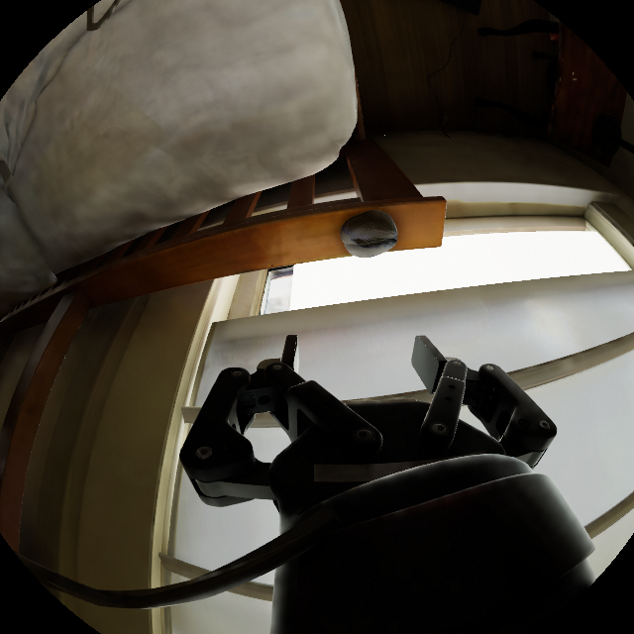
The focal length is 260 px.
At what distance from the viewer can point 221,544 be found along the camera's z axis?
0.567ft

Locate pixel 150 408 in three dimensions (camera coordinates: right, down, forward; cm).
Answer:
(-21.4, 11.8, 27.8)

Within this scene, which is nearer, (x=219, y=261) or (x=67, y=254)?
(x=219, y=261)

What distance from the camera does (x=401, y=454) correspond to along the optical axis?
0.240 ft

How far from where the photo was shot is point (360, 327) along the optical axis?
12.18 inches

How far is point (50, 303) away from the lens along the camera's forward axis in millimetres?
359

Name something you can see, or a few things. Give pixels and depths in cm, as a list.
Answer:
- bedside table (552, 131): 39.0 cm

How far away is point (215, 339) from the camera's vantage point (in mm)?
346

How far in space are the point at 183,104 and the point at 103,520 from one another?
0.543 metres

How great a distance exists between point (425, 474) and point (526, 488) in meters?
0.020

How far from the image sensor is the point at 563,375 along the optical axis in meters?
0.189

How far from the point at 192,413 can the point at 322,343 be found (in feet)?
0.566

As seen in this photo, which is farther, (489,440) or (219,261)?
(219,261)

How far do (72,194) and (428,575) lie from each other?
59.0 centimetres

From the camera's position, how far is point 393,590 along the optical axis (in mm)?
20

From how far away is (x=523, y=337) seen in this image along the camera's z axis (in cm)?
24.0

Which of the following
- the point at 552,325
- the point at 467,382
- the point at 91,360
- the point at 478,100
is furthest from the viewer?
the point at 478,100

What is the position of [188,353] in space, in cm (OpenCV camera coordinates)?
(-17.4, 4.9, 32.8)
